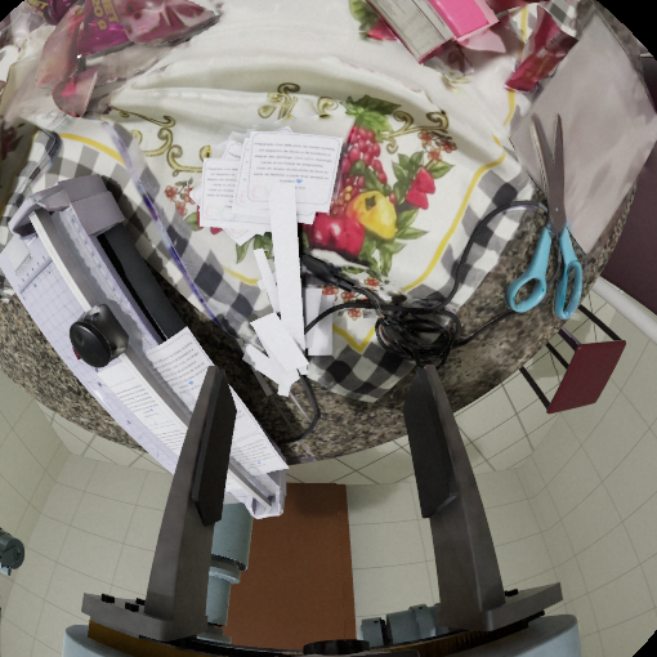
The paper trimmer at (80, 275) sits 0.163 m from the camera.
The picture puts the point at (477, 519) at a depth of 0.070 m.
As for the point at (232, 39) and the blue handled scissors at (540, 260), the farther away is the blue handled scissors at (540, 260).
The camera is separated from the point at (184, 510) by 0.069 m.
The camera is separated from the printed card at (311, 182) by 0.203 m.
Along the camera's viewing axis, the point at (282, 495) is 0.323 m out.
